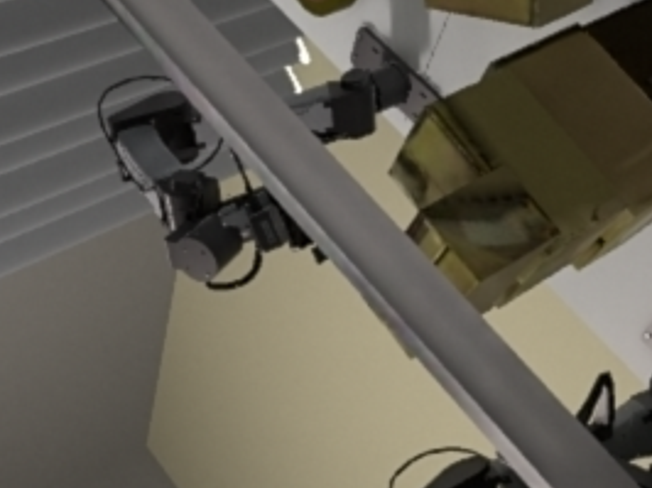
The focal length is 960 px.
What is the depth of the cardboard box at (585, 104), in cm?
97.3
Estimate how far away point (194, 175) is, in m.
1.151
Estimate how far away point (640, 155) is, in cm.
94.1
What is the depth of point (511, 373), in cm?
66.6
